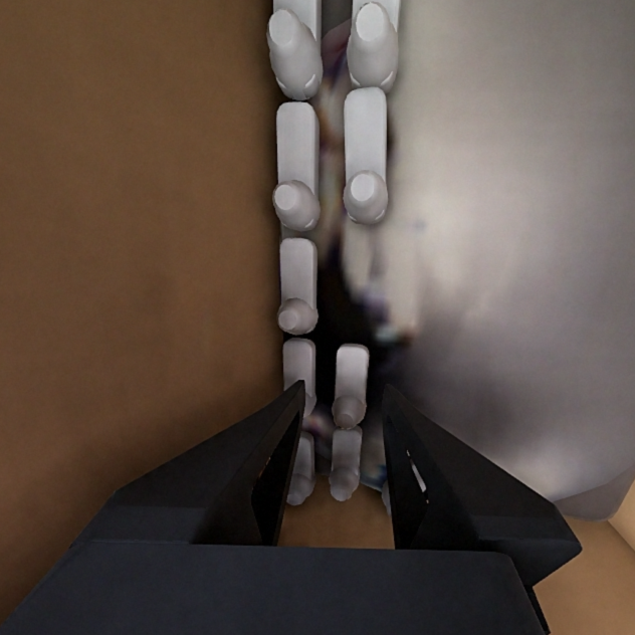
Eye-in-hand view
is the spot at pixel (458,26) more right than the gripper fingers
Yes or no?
yes

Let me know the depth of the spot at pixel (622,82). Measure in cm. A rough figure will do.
Looks like 9 centimetres.

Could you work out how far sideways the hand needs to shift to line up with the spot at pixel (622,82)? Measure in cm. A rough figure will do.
For the spot at pixel (622,82): 10 centimetres right.

